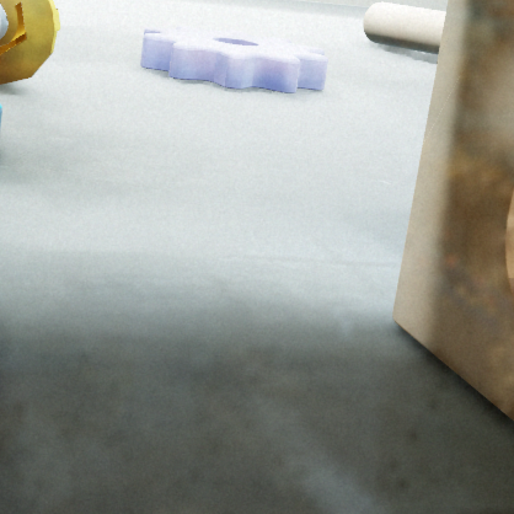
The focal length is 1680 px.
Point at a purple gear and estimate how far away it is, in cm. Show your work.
Location: (193, 51)
Edge pixels: (142, 46), (326, 72)
Apparent span = √((326 - 142)² + (72 - 46)²) = 186 px
True span ≈ 5.2 cm
Distance from the camera = focal length · true span / apparent span = 1680 · 5.2 / 186 = 47.0 cm
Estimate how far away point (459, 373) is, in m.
0.23
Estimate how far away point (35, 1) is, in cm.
39.9
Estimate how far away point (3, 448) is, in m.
0.18
